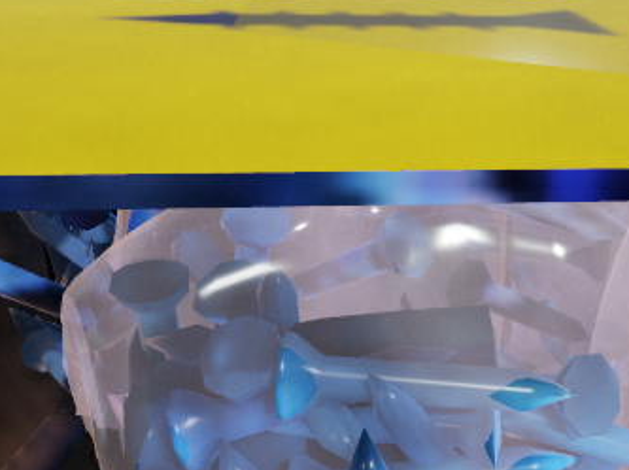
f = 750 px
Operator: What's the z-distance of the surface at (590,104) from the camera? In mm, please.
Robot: About 43 millimetres.
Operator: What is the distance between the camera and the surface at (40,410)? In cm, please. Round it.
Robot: About 15 centimetres.
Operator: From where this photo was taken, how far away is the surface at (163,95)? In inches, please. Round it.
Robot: About 2 inches.
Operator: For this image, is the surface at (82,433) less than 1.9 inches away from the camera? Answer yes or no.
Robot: No.
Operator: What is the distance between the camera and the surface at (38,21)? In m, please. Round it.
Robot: About 0.07 metres.
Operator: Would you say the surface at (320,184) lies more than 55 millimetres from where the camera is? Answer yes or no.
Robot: No.
